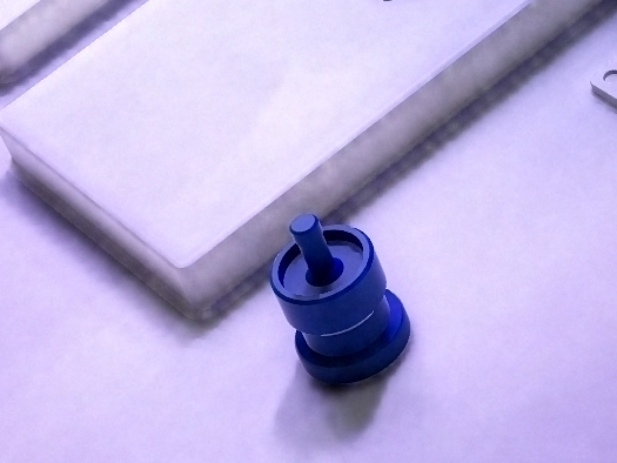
Q: Distance of the spot at column 195, row 21 from the lens in mm?
A: about 446mm
Q: For this image, determine the depth of the spot at column 327, row 82. Report lengths in mm.
A: about 427mm
Q: How far is the spot at column 582, row 193 to the spot at column 327, row 82 in mm?
A: about 40mm
Q: For this image, determine the depth of the spot at column 71, row 155. Report lengths in mm.
A: about 434mm
Q: Depth reading at the spot at column 202, row 44 in mm?
A: about 442mm
